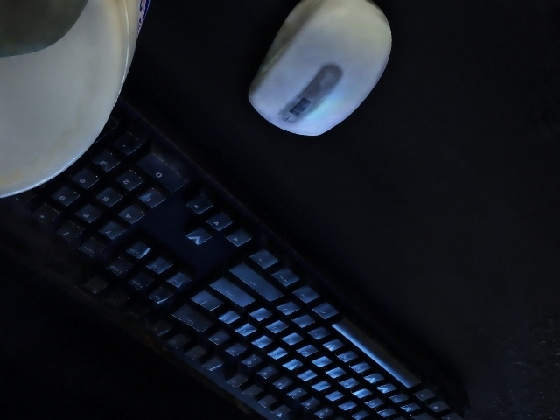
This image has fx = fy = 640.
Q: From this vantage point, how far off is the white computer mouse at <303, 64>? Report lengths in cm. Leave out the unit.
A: 35.3
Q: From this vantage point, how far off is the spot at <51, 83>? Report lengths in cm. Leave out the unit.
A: 16.1
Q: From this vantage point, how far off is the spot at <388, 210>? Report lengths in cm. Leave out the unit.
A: 46.5
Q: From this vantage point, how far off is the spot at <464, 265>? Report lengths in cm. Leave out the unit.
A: 50.2
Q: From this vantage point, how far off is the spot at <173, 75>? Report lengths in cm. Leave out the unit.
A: 39.4
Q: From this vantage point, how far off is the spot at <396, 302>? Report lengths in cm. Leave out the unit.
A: 53.0
